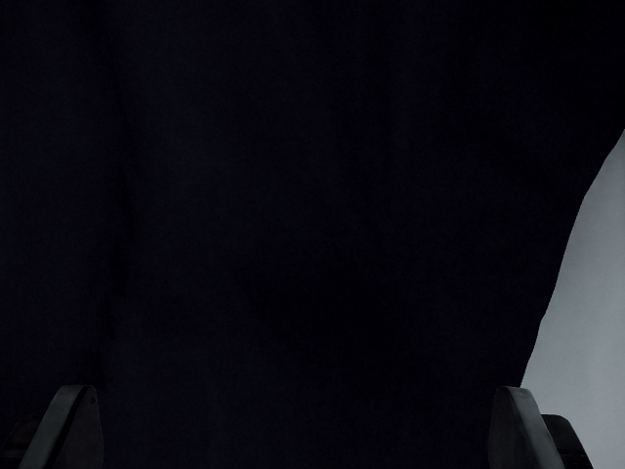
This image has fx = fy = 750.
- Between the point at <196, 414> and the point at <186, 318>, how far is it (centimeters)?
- approximately 3.1 centimetres
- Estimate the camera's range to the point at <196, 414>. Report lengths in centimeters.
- approximately 21.1 centimetres
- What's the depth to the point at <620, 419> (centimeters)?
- approximately 29.0 centimetres
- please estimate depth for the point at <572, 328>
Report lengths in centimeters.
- approximately 27.3 centimetres
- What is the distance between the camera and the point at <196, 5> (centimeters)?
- approximately 16.0 centimetres
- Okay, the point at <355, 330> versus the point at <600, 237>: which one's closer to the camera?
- the point at <355, 330>
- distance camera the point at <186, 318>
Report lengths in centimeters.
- approximately 19.9 centimetres
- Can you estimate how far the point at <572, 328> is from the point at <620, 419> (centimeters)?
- approximately 4.8 centimetres
